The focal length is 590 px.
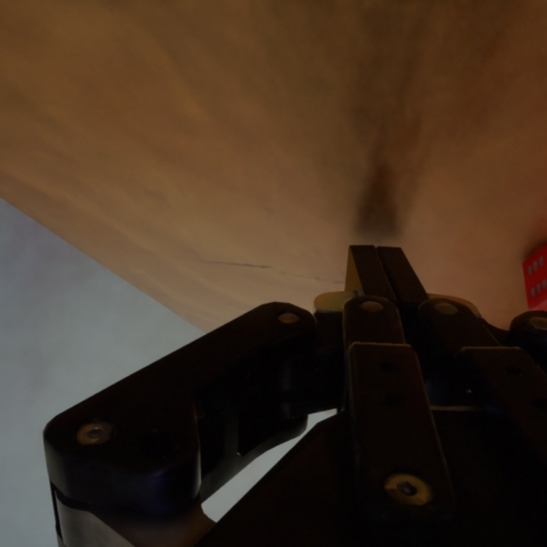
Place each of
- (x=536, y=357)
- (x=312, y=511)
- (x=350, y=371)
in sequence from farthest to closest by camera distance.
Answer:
(x=536, y=357) → (x=350, y=371) → (x=312, y=511)

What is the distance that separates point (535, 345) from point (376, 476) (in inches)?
2.36

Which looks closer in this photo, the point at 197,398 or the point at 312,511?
the point at 312,511

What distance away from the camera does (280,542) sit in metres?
0.07

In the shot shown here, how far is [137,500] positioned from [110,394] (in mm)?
19

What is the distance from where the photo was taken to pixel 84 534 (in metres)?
0.09

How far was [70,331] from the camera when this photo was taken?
684 millimetres

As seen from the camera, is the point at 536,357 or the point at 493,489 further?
the point at 536,357

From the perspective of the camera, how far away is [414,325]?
0.432 ft

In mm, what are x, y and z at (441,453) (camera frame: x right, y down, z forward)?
(22, 24, 79)

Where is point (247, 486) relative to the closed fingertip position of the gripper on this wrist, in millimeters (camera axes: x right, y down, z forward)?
(-53, 202, 390)

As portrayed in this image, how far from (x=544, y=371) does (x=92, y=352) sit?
1.996 feet

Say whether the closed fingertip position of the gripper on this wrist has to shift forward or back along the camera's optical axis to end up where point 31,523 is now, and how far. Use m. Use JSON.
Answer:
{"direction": "forward", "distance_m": 0.440}

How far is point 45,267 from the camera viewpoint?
0.73 metres

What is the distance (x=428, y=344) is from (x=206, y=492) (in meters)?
0.06

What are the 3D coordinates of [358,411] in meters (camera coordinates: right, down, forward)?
(0.012, 0.020, 0.087)

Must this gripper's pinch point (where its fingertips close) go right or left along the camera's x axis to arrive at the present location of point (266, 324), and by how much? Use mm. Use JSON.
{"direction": "left", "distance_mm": 30}

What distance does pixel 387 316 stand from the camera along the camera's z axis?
0.12m

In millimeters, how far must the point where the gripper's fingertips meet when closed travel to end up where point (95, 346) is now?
551

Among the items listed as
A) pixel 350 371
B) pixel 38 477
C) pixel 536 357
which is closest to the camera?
pixel 350 371

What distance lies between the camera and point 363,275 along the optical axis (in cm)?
14.7

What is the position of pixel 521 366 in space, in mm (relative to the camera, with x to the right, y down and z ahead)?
(41, 16, 99)

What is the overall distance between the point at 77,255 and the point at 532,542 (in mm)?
703

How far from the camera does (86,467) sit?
81mm

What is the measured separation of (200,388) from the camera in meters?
0.10

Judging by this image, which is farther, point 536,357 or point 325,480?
point 536,357
